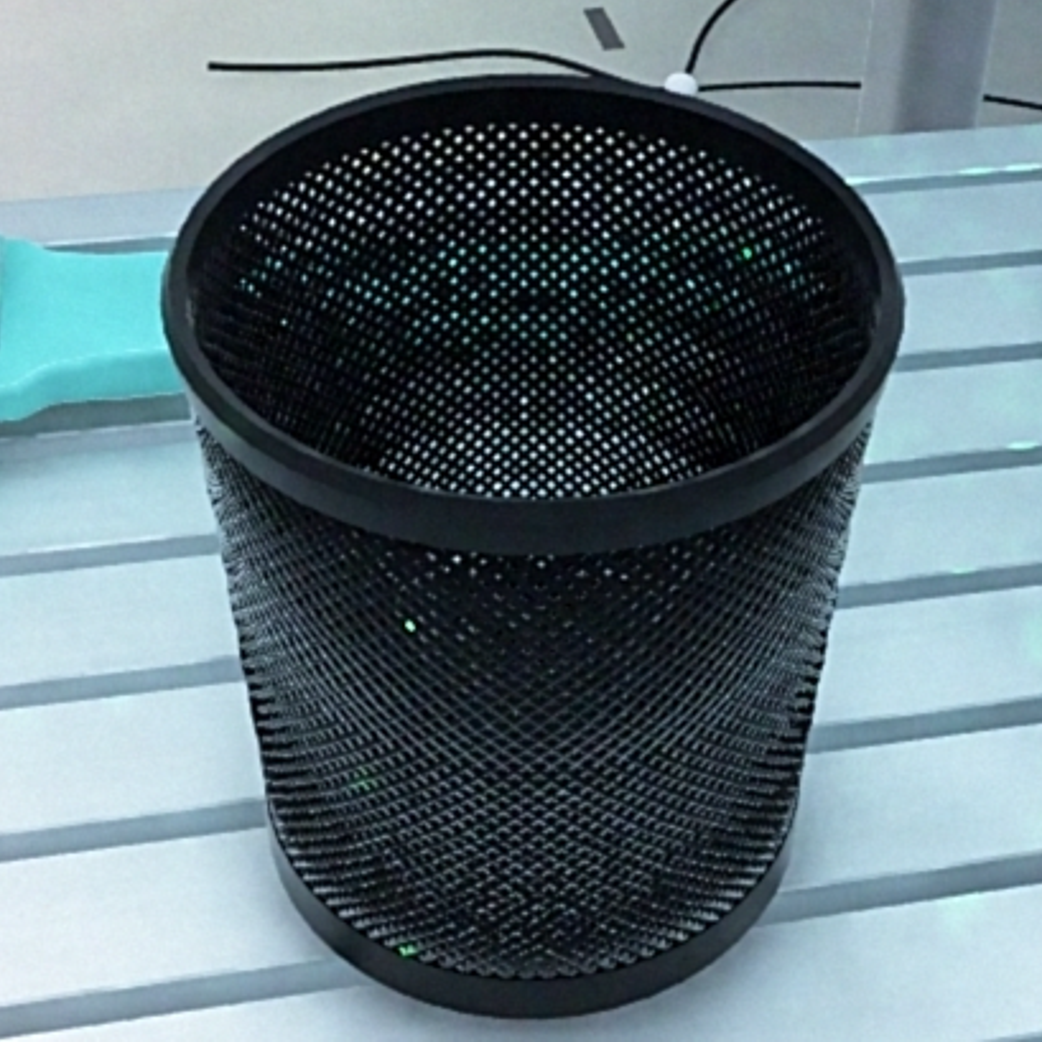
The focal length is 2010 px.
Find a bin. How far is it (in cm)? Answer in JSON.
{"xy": [421, 729], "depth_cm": 23.1}
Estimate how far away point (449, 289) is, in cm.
28.2
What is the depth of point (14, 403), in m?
0.341
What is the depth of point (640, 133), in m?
0.268
